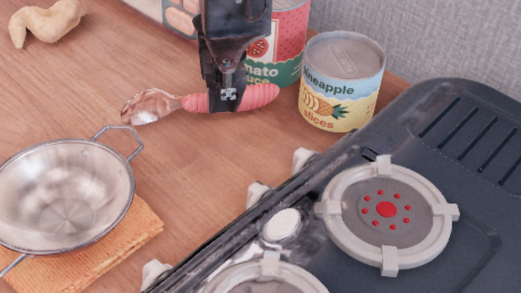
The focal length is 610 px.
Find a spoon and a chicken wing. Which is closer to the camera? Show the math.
Spoon: pixel (155, 109), depth: about 49.7 cm
Chicken wing: pixel (63, 22), depth: about 56.4 cm
Comparison: 49.7 < 56.4
Answer: spoon
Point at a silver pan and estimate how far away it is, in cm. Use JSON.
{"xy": [17, 198], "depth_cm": 41.9}
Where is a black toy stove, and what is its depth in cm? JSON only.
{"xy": [420, 216], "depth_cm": 38.4}
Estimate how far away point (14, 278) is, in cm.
38.6
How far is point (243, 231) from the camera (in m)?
0.372
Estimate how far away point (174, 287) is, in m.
0.343
